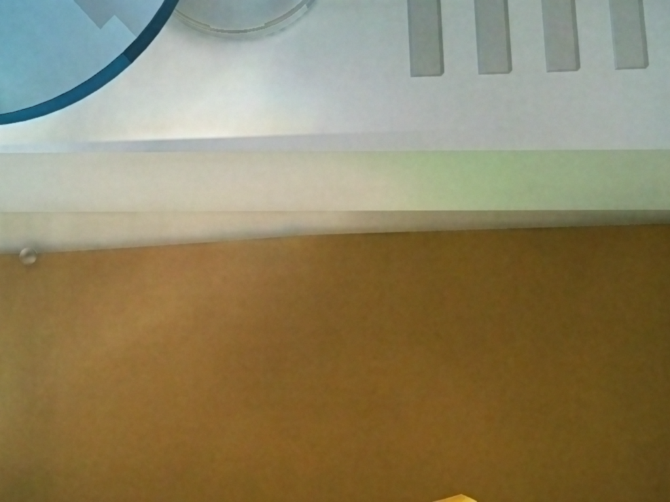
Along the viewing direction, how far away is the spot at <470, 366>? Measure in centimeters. 26.7 centimeters
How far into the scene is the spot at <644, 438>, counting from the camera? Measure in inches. 10.3 inches
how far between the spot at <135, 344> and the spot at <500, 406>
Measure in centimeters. 14.2 centimeters
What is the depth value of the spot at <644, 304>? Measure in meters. 0.269 meters
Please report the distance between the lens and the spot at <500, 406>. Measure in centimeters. 26.5 centimeters
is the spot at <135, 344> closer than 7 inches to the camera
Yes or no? no
